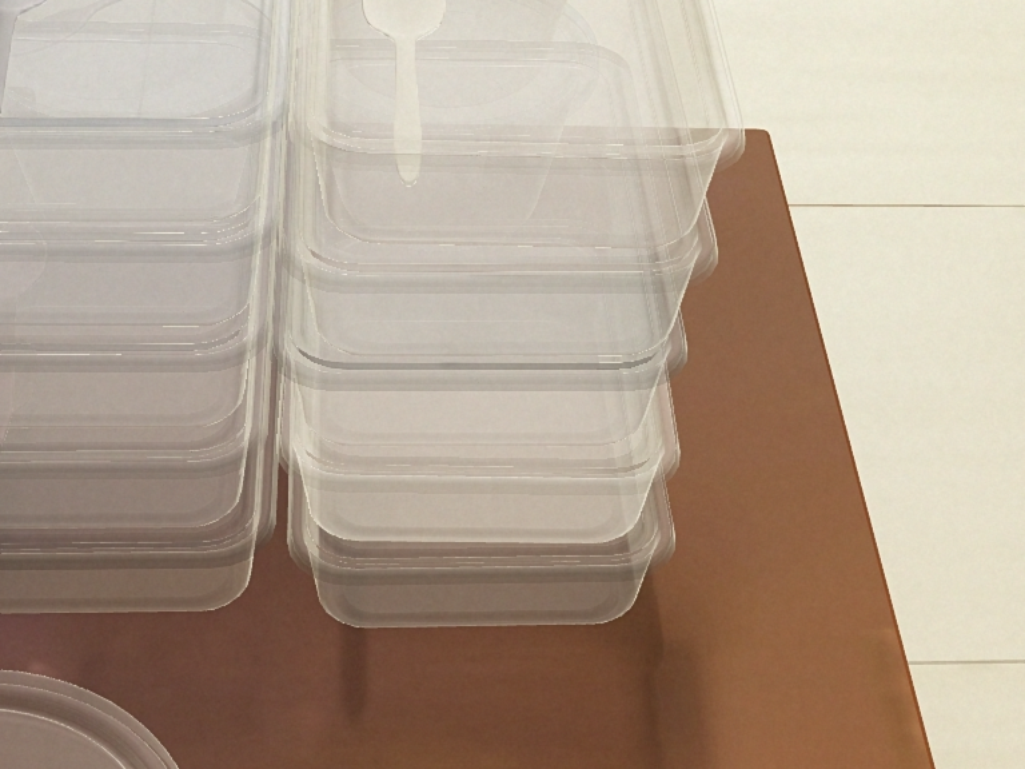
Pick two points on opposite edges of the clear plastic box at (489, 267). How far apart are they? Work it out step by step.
Physical size ≈ 10.9 cm
Endpoints: (279, 231), (680, 301)
Size in pixels = √((680 - 279)² + (301 - 231)²) = 407 px
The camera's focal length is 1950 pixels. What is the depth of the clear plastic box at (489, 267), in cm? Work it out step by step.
Depth = focal length × physical size / size in pixels = 1950 × 10.9 / 407 = 52.2 cm
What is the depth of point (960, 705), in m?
0.966
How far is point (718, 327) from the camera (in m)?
0.734
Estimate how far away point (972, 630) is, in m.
1.004
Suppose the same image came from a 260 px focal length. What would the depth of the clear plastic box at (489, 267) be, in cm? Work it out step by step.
Depth = focal length × physical size / size in pixels = 260 × 10.9 / 407 = 7.0 cm
